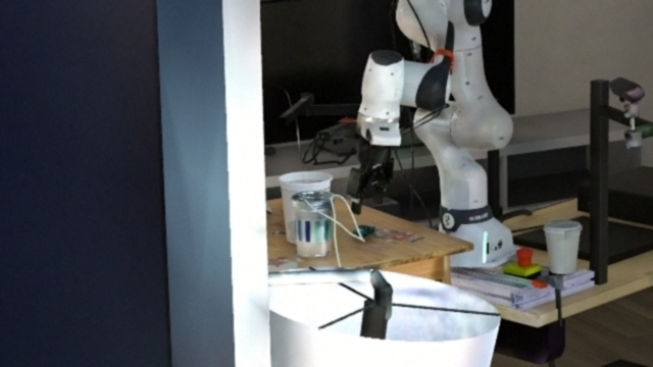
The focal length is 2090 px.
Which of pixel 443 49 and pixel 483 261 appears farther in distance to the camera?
pixel 483 261

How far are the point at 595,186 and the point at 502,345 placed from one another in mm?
438

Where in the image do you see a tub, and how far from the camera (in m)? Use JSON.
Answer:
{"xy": [560, 261], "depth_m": 4.946}

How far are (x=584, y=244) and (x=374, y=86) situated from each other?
1.144 metres

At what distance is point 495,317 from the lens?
9.690 feet

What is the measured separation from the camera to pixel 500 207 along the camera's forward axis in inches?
216.63

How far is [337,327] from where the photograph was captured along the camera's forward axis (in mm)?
3097

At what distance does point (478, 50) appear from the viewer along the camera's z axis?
488.0 cm

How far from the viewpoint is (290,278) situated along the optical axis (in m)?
2.899

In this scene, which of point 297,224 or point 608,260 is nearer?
point 297,224

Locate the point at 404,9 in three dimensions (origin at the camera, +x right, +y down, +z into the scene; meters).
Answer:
(0.172, -0.383, 4.602)

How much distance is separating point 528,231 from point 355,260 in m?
1.277

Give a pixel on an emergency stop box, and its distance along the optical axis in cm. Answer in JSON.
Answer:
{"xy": [522, 270], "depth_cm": 495.7}

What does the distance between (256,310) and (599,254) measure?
8.441ft

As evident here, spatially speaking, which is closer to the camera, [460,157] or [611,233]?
[460,157]

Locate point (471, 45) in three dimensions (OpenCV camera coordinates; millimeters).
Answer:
(338, -322, 4862)

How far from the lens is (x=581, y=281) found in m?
4.982

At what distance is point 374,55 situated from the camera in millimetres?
4376

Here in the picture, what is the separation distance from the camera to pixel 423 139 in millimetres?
4989
